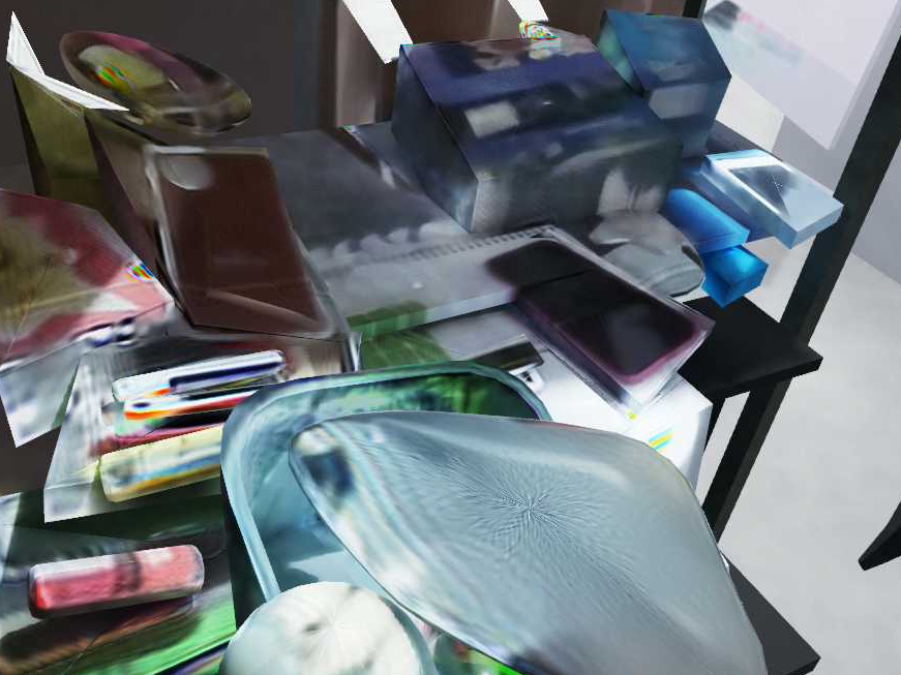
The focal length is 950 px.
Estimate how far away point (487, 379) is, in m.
0.333
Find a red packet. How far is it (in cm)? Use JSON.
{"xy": [43, 262], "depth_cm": 47.0}
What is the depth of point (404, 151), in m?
0.789
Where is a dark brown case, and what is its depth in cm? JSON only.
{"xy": [253, 271], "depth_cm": 51.8}
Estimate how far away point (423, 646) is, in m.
0.254
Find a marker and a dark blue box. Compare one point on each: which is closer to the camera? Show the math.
Marker: at (150, 463), depth ≈ 40.9 cm
Dark blue box: at (606, 149), depth ≈ 74.5 cm
Compare the depths: 40.9 < 74.5
Closer to the camera: marker
